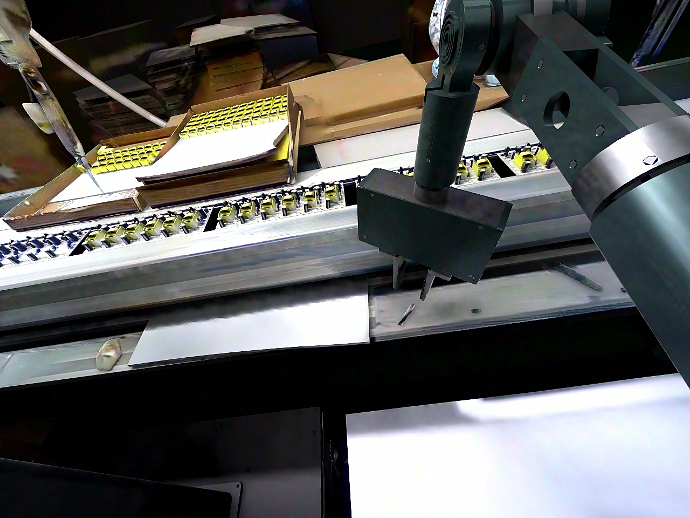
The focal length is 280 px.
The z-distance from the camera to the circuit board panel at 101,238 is 0.487 m.
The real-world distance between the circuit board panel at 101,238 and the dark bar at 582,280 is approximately 0.790 m.
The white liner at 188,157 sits 0.547 m from the camera.
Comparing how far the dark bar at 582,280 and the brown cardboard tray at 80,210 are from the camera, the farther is the brown cardboard tray.
